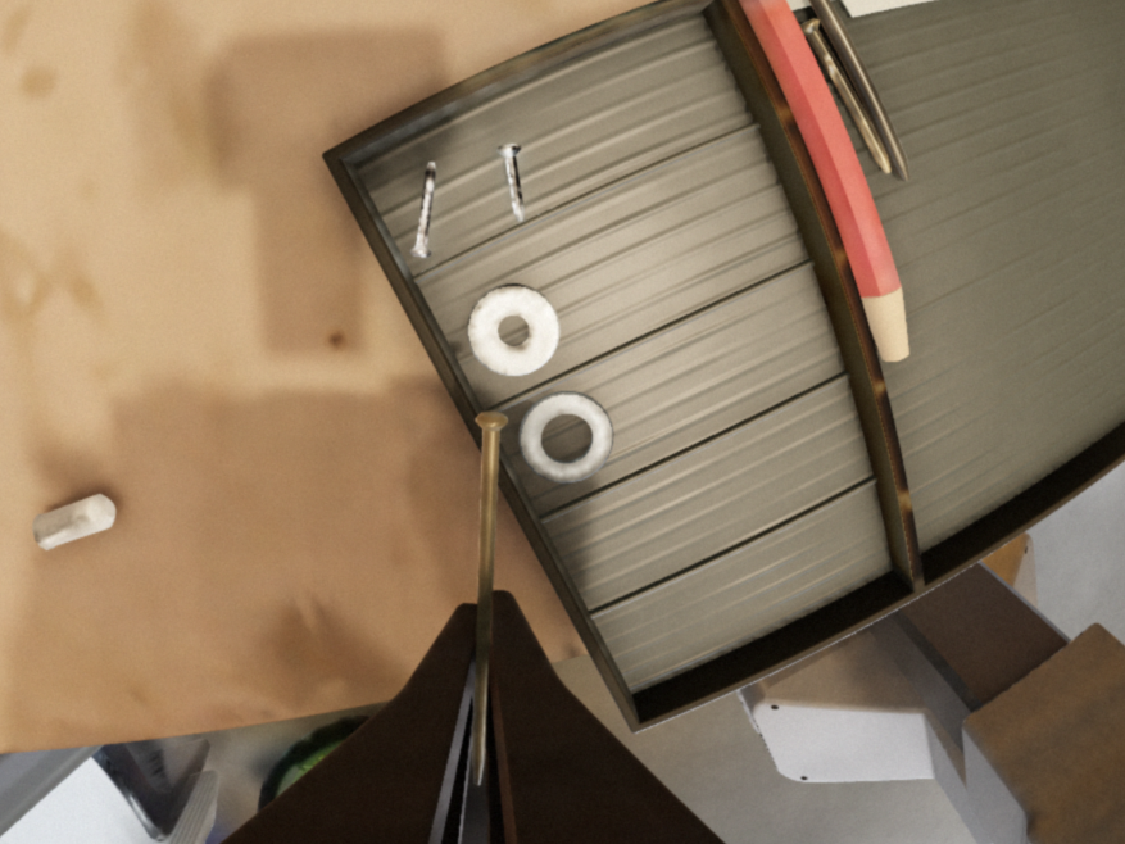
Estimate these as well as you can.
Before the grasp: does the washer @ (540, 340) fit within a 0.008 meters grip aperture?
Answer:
No
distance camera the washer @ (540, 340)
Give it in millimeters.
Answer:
134 millimeters
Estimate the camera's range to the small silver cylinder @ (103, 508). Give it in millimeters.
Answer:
146 millimeters
